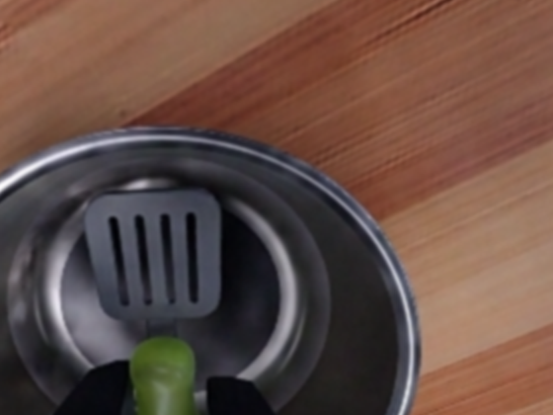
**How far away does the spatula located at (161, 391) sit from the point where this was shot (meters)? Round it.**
0.11 m.

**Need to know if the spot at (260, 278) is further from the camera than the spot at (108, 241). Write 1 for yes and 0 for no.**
1

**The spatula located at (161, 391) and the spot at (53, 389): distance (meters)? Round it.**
0.05 m.

